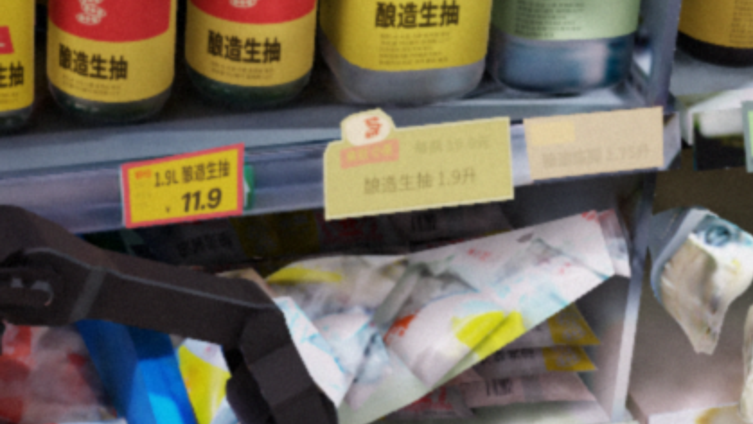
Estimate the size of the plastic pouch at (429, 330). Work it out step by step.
True span ≈ 8.5 cm
Edges: (399, 359), (474, 288)
Span in pixels = √((474 − 399)² + (359 − 288)²) = 103 px
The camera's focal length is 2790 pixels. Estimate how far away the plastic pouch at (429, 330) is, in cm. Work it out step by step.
Depth = focal length × true span ÷ span in pixels = 2790 × 8.5 ÷ 103 = 230.2 cm
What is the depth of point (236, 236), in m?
2.455
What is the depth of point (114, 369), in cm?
228.5
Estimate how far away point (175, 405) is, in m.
2.203
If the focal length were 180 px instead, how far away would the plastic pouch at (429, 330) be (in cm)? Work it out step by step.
Depth = focal length × true span ÷ span in pixels = 180 × 8.5 ÷ 103 = 14.9 cm
